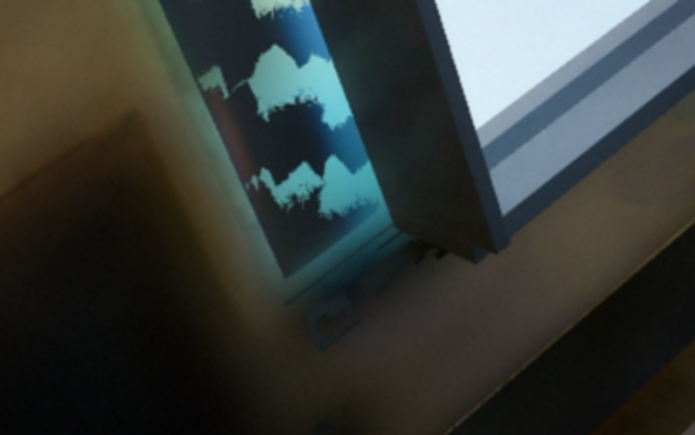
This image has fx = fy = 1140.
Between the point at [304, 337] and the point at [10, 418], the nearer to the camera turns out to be the point at [10, 418].
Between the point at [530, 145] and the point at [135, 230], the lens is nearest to the point at [135, 230].
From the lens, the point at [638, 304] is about 1520 mm away.
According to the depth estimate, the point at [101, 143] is 998 mm from the camera.
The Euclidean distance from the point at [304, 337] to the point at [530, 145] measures 316 mm.
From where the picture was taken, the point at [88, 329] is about 1042 mm away.
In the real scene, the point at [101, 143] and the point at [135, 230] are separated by 92 mm, point to point.
